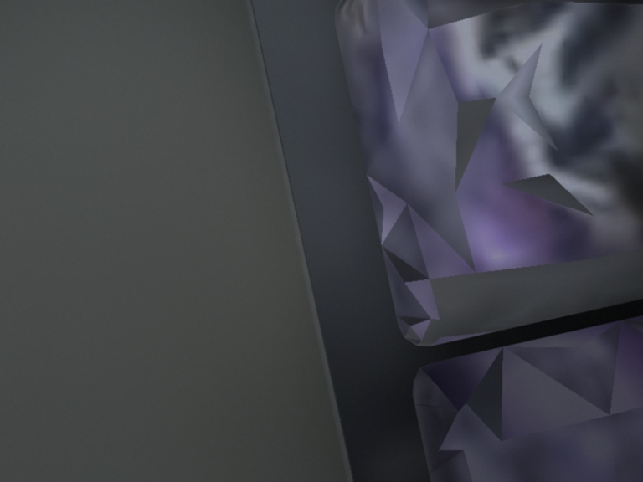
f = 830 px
the surface at (500, 44) z-depth (cm) ... 38.8
the surface at (361, 130) camera distance (cm) ... 44.3
camera-to-surface at (535, 453) distance (cm) ... 41.3
distance from camera to the surface at (561, 372) (cm) ... 42.9
the surface at (602, 174) camera distance (cm) ... 38.3
the surface at (630, 87) distance from viewpoint (cm) ... 39.3
direct distance the surface at (361, 130)–the surface at (408, 179) (cm) ... 4.4
the surface at (408, 179) depth from viewpoint (cm) ... 41.9
